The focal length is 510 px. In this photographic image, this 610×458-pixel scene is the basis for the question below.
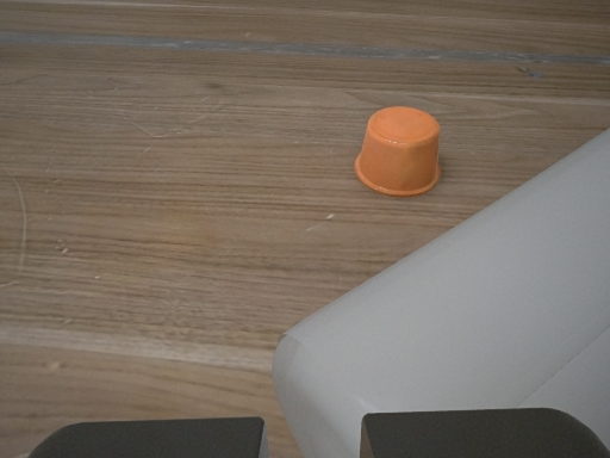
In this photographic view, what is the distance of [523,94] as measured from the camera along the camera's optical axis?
0.45 metres

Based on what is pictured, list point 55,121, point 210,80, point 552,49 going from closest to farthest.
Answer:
point 55,121
point 210,80
point 552,49

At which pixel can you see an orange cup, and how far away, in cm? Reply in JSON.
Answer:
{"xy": [405, 172], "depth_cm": 34.0}

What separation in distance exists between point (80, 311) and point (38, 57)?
333mm

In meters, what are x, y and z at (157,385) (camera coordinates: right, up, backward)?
(-0.072, -0.076, -0.250)

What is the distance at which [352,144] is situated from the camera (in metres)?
0.40

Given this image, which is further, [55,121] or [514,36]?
[514,36]

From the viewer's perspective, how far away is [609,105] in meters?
0.44

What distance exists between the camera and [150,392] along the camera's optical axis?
247 millimetres

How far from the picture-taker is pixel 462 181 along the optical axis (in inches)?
14.28

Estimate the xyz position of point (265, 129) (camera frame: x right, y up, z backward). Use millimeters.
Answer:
(-32, 80, -410)

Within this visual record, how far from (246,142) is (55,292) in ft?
0.58

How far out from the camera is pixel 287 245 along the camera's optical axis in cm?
31.8

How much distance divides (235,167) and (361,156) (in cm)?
9.2

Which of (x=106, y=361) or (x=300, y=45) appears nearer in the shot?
(x=106, y=361)

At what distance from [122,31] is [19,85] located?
0.13 m

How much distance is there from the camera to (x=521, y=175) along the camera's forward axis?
0.37 meters

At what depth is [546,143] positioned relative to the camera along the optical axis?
0.40 m
